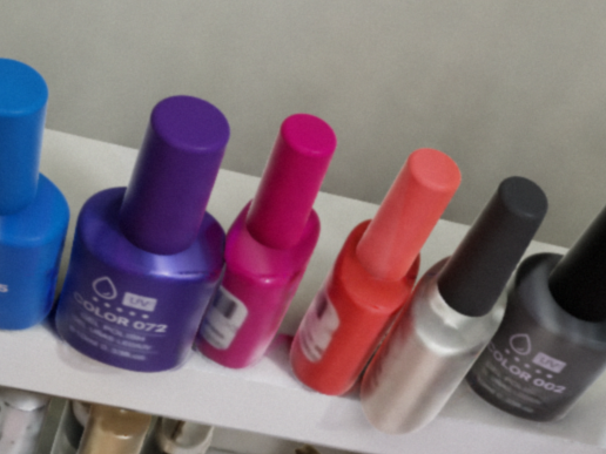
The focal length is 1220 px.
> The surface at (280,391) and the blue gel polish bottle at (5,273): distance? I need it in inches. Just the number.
2.9
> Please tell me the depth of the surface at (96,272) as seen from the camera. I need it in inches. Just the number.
10.0
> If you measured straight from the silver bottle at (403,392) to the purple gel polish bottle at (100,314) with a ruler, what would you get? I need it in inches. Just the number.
2.8
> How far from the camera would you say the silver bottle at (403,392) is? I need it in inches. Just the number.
11.0
